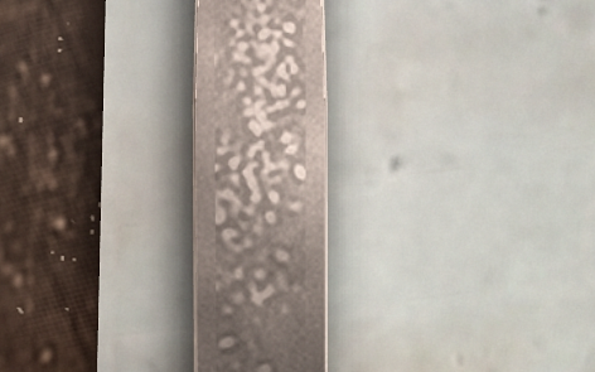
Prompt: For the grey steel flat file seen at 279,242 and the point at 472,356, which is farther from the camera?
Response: Of the two, the grey steel flat file seen at 279,242 and the point at 472,356, the farther is the point at 472,356.

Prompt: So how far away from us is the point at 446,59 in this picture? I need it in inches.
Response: The point at 446,59 has a depth from the camera of 5.8 in.

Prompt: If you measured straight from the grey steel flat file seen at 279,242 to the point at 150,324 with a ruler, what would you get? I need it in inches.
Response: The distance separating the grey steel flat file seen at 279,242 and the point at 150,324 is roughly 1.4 in.

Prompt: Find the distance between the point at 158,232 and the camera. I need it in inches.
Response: From where the picture was taken, the point at 158,232 is about 5.5 in away.

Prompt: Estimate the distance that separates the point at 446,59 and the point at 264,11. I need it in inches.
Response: The distance from the point at 446,59 to the point at 264,11 is 1.8 in.

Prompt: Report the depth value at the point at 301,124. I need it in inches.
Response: The point at 301,124 appears at a camera distance of 5.1 in.

